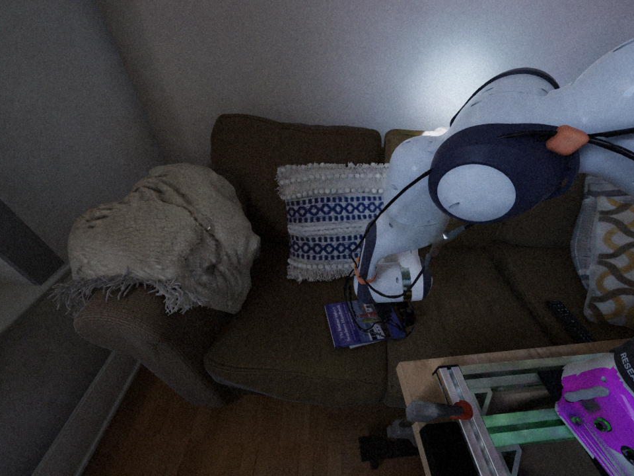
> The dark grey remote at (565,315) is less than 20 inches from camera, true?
no
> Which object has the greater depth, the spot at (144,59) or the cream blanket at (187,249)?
the spot at (144,59)
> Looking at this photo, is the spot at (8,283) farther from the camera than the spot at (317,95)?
no
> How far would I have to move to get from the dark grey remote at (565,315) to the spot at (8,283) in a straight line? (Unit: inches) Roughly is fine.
~68 inches
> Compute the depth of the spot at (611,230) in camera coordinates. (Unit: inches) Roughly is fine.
~31 inches
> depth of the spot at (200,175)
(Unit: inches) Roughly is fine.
~36 inches
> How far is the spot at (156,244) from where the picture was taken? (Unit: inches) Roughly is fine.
~28 inches
